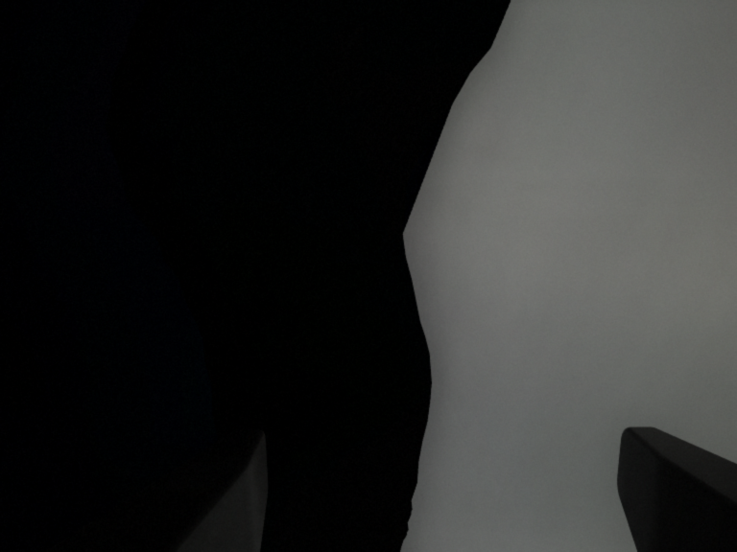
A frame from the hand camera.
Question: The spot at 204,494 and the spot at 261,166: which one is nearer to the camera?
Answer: The nearer one is the spot at 204,494.

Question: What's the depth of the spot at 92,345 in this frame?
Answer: Looks like 11.6 cm.

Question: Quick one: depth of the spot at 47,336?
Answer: Depth: 11.8 cm.

